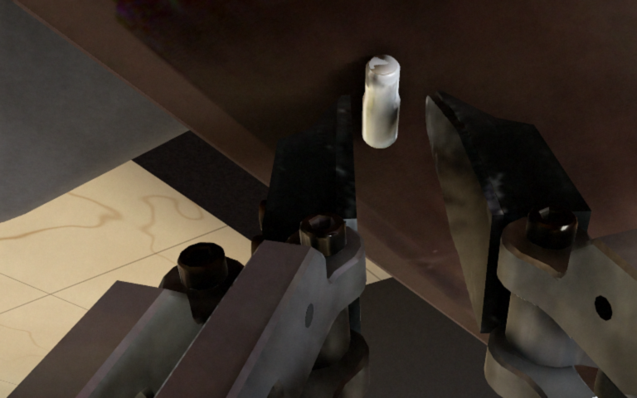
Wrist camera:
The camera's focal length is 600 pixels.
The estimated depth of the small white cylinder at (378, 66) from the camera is 12.4cm.
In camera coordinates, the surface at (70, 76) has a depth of 39.7cm.
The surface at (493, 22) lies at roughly 12.1cm from the camera.
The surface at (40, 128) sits 44.1cm from the camera.
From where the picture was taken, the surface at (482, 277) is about 8.3cm away.
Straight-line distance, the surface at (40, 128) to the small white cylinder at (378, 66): 38.4cm.
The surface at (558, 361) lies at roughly 7.2cm from the camera.
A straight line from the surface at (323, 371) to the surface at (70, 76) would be 37.6cm long.
